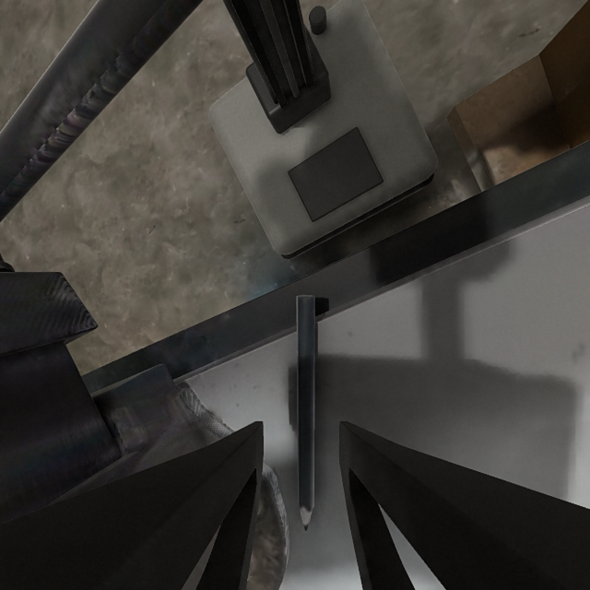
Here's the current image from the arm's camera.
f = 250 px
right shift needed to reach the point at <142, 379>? No.
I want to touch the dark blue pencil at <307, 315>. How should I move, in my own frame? 0.3 cm right, 4.1 cm up, 1.4 cm forward.
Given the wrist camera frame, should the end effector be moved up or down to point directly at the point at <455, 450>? Down.
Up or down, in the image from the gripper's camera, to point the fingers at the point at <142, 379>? Up.
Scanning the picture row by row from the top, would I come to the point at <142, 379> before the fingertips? Yes.
